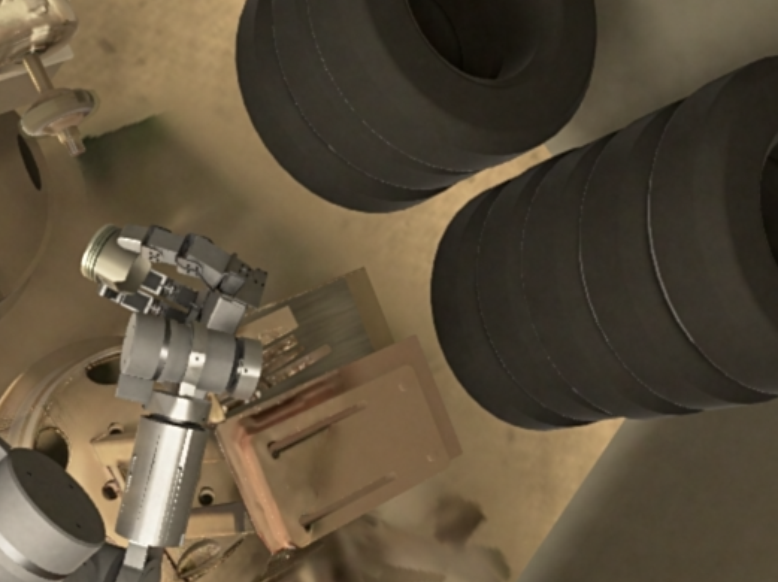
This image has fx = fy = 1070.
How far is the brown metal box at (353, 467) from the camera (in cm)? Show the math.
Real size: about 18.1 cm
Edge pixels: (323, 401), (372, 508)
Size in the image = sqrt((372 - 323)^2 + (508 - 401)^2) = 118 px
Depth = focal length * real size / size in the image = 1070 * 18.1 / 118 = 164.1 cm
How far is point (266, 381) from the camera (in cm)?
165.7
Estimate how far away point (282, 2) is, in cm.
256.2
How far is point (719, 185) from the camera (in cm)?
218.2
